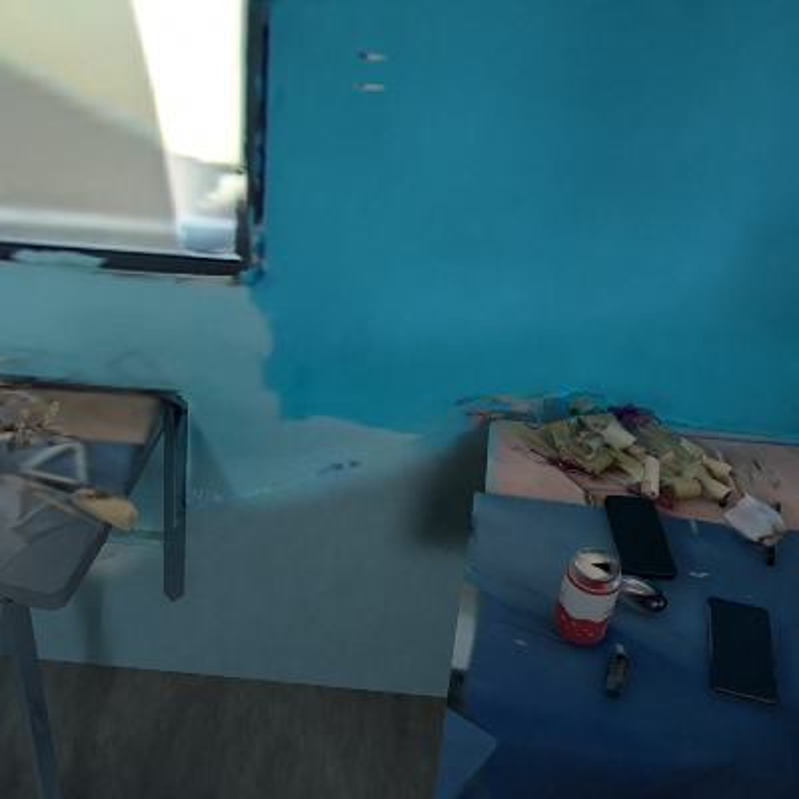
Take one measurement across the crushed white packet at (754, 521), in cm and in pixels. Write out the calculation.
Physical size ≈ 7.8 cm
Edges: (735, 505), (778, 541)
Size in pixels = sqrt((778 - 735)^2 + (541 - 505)^2) = 56 px
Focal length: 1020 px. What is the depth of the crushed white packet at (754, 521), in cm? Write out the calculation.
Depth = focal length * physical size / size in pixels = 1020 * 7.8 / 56 = 142.1 cm
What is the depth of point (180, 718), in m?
2.055
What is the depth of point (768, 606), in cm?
133.1
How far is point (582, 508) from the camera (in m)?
1.470
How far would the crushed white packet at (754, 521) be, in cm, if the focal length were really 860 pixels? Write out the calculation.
Depth = focal length * physical size / size in pixels = 860 * 7.8 / 56 = 119.8 cm
